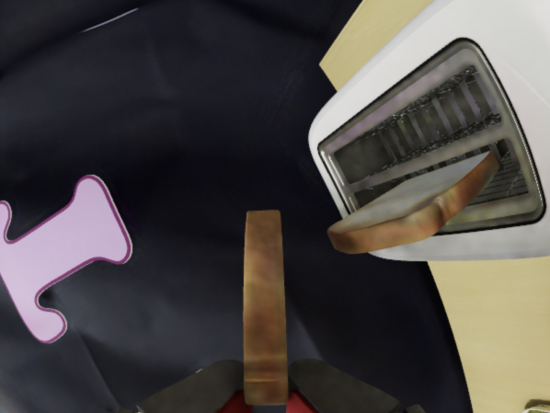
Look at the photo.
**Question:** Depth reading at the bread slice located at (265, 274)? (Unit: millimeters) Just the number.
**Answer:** 112

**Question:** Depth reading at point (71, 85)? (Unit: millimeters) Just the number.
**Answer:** 419

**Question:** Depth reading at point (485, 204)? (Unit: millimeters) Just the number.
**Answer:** 110

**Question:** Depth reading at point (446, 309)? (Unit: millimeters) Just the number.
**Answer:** 365

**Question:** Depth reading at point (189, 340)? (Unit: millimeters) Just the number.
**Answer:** 398

